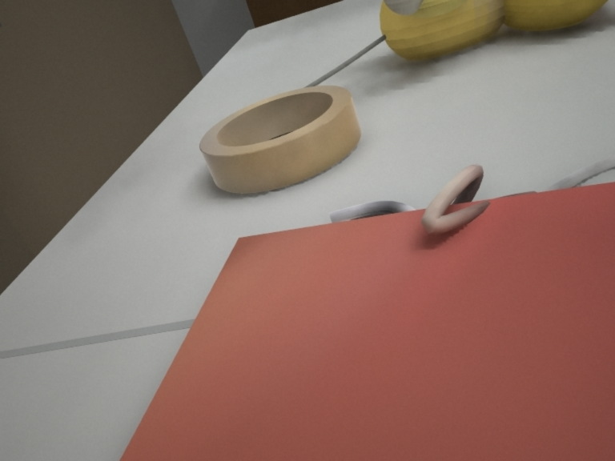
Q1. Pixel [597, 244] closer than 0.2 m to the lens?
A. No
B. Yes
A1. B.

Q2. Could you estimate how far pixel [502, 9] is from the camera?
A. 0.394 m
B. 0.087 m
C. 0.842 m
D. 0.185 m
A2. A.

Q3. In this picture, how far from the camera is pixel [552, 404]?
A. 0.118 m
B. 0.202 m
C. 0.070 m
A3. A.

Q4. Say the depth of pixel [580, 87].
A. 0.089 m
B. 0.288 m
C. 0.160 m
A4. B.

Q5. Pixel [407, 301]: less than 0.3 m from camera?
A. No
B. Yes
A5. B.

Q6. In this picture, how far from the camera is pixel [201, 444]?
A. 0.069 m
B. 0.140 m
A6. B.

